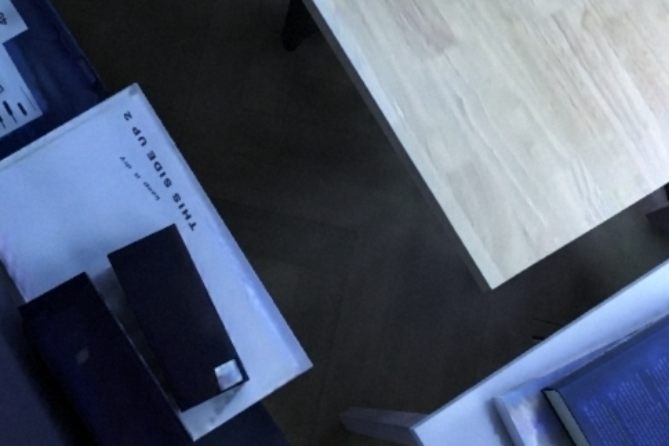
Let's figure out how wide the black box at pixel x=174, y=286 is. (in centimetres) Answer in a sentence.
Answer:
I'd estimate 8.8 centimeters.
For the dark blue book at pixel x=654, y=408 and the black box at pixel x=174, y=286, which is farther from the camera? Tell me briefly.
Answer:
Farther: the black box
How long does the black box at pixel x=174, y=286 measure from end to end? (in centimetres) Answer in a sentence.
Answer:
I'd say 20.2 centimeters.
